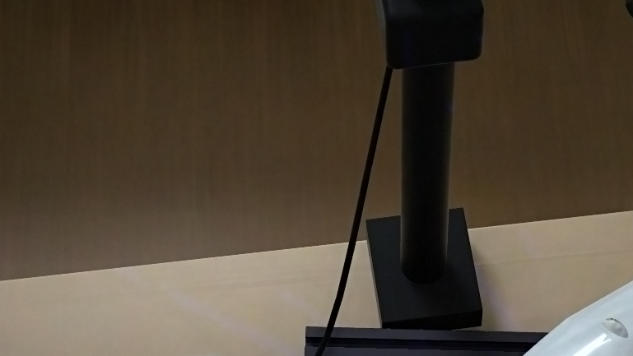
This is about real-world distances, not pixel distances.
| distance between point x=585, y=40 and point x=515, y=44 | 0.09 m |
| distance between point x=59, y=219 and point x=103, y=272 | 0.91 m |
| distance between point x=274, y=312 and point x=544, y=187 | 0.98 m |
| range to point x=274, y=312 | 1.43 m |
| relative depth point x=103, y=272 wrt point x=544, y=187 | -0.91 m |
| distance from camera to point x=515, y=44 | 2.48 m |
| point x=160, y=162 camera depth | 2.40 m |
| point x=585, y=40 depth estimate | 2.48 m |
